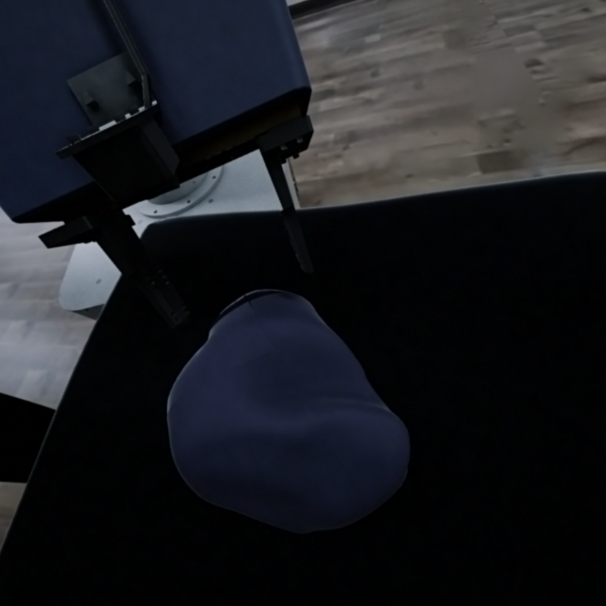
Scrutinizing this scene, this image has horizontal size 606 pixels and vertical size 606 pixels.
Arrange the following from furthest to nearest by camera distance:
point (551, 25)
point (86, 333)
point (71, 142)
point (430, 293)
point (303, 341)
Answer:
point (551, 25) > point (86, 333) > point (430, 293) > point (303, 341) > point (71, 142)

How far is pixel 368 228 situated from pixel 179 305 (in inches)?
7.45

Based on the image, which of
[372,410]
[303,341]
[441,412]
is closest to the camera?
[372,410]

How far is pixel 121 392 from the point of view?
209 mm

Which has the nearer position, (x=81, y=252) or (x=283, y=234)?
(x=283, y=234)

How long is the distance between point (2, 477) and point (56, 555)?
0.09 m

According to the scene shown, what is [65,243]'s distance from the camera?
125 mm

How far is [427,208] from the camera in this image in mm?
237

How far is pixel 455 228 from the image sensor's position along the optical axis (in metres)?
0.22

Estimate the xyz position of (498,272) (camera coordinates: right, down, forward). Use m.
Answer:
(0.156, -0.024, 0.188)

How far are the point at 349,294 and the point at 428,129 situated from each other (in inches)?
44.82

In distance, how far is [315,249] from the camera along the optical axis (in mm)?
250

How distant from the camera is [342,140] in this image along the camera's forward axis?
108.2cm

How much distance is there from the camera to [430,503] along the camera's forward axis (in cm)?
14.1

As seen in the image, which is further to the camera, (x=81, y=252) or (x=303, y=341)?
(x=81, y=252)

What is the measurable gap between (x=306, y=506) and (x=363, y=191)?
38.79 inches

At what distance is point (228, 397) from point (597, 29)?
1976 mm

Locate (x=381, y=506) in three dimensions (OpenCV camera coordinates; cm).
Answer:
(5.0, 12.8, 14.7)

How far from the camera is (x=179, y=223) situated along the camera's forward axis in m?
0.30

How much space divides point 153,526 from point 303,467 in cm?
15.0

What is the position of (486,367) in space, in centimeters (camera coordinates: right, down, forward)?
(12.8, 4.5, 16.2)

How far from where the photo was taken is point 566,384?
144 mm

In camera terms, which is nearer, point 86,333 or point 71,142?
point 71,142
